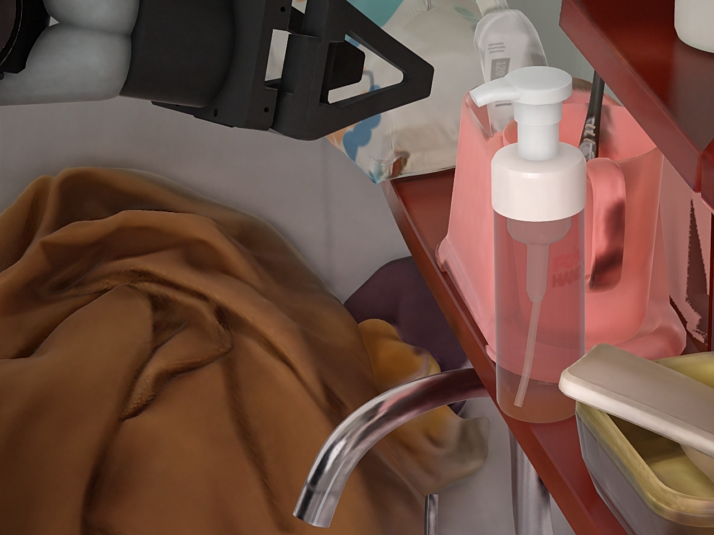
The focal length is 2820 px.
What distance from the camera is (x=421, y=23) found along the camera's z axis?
1670 millimetres

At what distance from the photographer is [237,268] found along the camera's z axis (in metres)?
1.792

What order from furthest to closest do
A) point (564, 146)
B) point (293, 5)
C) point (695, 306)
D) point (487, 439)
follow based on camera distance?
point (487, 439)
point (293, 5)
point (695, 306)
point (564, 146)

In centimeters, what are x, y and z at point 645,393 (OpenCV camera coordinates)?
(12.9, 5.6, 126.0)

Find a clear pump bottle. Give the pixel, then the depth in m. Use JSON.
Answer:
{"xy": [543, 302], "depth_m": 1.340}

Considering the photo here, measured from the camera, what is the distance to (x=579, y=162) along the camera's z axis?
1.324m

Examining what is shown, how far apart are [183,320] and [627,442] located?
1.861 feet

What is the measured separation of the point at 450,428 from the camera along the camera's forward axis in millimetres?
1876

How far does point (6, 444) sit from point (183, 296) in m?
0.154

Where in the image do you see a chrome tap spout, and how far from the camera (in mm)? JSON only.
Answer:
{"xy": [338, 455], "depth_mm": 1482}

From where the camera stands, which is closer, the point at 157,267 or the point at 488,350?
the point at 488,350

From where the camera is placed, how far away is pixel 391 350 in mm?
1899

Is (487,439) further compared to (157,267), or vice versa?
(487,439)

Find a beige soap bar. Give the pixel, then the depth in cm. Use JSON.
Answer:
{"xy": [662, 394], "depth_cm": 126.2}

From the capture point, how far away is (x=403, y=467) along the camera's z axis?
6.024 feet

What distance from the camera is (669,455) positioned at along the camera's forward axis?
4.247 feet

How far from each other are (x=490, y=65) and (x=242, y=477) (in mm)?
314

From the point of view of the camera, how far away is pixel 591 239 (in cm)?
138.7

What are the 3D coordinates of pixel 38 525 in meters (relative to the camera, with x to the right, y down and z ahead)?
(-0.187, 0.151, 1.654)

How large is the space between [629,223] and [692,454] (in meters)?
0.152
